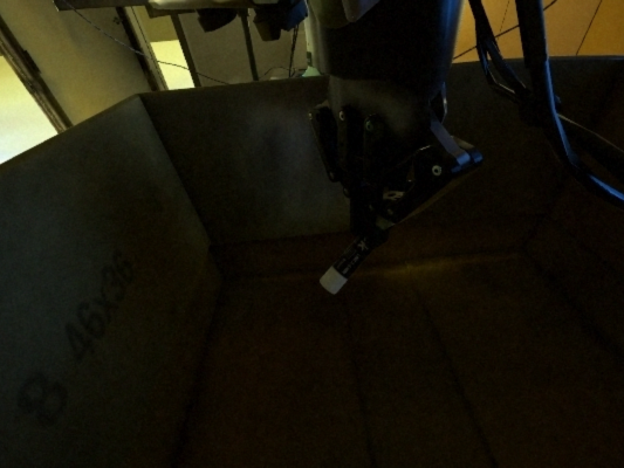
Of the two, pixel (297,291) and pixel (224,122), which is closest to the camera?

pixel (224,122)

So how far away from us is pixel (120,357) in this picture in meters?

approximately 0.188 m

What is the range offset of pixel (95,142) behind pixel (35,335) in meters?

approximately 0.053 m

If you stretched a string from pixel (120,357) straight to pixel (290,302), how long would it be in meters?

approximately 0.204 m

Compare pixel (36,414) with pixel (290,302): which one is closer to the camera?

pixel (36,414)

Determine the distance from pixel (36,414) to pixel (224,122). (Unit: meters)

approximately 0.237 m

